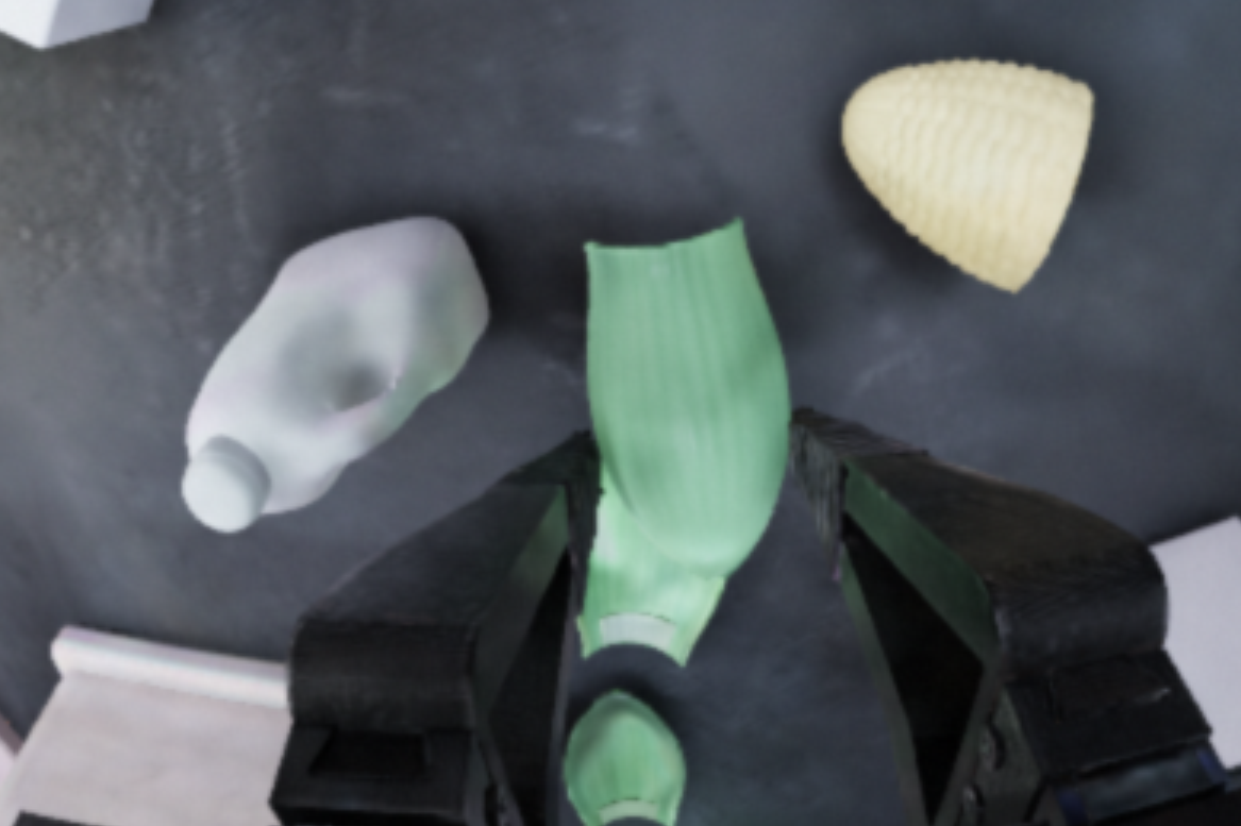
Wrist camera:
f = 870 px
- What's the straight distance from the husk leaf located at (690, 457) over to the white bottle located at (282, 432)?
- 65 mm
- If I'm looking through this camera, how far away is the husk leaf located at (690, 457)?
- 141 mm
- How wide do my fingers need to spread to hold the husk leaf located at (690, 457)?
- 33 mm
